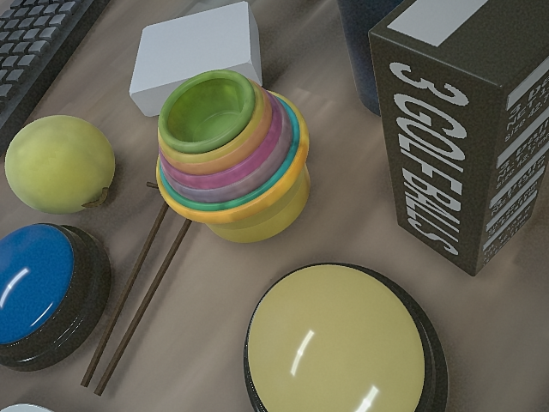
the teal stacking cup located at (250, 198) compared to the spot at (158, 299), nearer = The teal stacking cup located at (250, 198).
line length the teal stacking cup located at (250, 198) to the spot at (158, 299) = 3.5 in.
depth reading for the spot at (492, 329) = 7.9 in.
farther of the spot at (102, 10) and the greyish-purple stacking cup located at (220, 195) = The spot at (102, 10).
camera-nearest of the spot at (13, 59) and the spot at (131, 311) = The spot at (131, 311).
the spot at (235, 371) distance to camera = 8.8 in.
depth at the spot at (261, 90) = 8.7 in.
